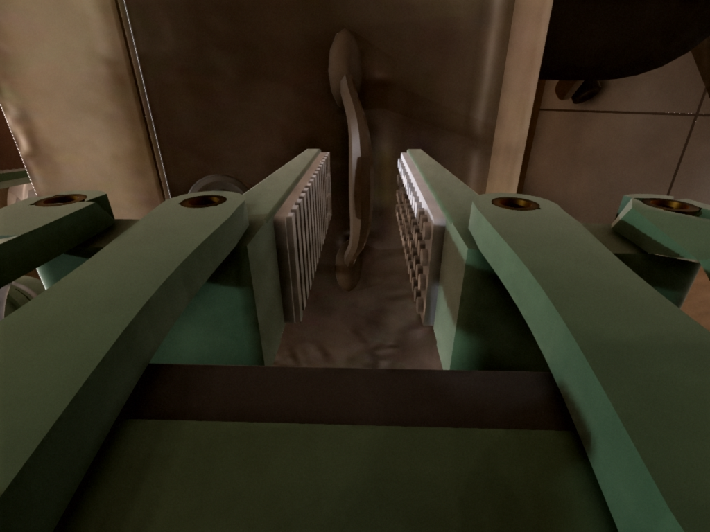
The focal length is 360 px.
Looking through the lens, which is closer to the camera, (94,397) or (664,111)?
(94,397)

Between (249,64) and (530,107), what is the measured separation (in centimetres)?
12.9

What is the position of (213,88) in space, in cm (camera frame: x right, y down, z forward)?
(-4.8, -6.0, 12.2)

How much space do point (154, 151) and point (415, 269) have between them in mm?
106

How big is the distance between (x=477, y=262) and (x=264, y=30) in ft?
0.39

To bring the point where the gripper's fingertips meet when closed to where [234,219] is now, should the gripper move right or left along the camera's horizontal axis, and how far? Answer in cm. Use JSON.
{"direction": "left", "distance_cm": 1.8}

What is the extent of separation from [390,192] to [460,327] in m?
0.12

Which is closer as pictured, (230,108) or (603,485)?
(603,485)

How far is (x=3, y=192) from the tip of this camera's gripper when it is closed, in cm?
72.4

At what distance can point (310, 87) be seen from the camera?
0.435 ft

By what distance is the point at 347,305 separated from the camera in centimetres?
17.9

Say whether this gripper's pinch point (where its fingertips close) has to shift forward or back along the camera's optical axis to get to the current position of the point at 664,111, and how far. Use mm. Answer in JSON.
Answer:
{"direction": "forward", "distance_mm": 518}

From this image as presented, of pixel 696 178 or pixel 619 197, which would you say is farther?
pixel 619 197

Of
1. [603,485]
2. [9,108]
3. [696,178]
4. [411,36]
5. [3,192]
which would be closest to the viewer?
[603,485]

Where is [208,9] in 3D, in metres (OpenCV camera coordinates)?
(-0.046, -0.081, 0.113)

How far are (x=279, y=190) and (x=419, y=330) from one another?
15.1cm

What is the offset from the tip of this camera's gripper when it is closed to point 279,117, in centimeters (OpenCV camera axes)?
(-3.1, -2.8, 1.1)

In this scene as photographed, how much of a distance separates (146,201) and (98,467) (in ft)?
0.43

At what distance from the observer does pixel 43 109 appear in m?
0.11

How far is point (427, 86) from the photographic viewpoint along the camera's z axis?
148 millimetres

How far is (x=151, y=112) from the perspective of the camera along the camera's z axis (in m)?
0.12

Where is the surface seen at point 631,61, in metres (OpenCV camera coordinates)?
(0.294, -0.217, 0.382)

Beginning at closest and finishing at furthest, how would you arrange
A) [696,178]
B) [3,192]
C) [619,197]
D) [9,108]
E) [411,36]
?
1. [9,108]
2. [411,36]
3. [3,192]
4. [696,178]
5. [619,197]

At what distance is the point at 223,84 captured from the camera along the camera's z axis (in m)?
0.12

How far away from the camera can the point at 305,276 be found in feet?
0.25

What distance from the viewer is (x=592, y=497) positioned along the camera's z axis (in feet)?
0.06

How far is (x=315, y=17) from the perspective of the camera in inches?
4.88
